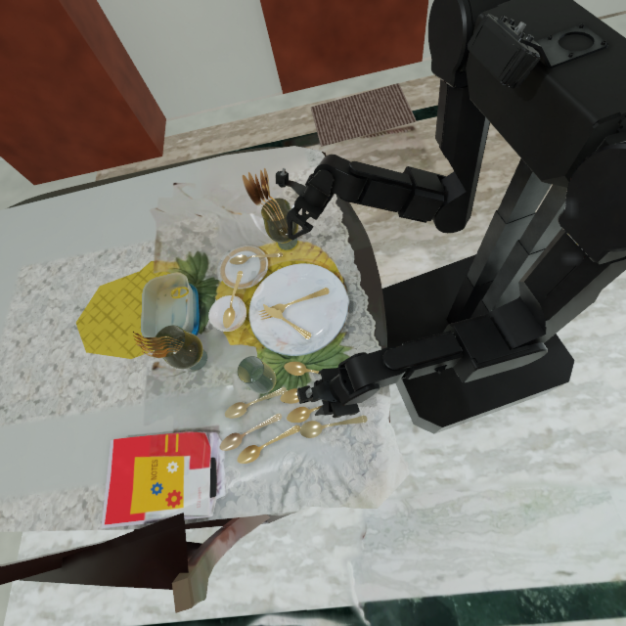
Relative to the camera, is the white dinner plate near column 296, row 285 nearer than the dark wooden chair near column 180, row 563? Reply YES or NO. NO.
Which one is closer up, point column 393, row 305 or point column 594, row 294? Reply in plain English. Point column 594, row 294, it seems.
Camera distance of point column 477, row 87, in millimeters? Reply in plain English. 567 mm or so.
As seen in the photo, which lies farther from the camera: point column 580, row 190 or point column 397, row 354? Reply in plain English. Point column 397, row 354 sits farther back.
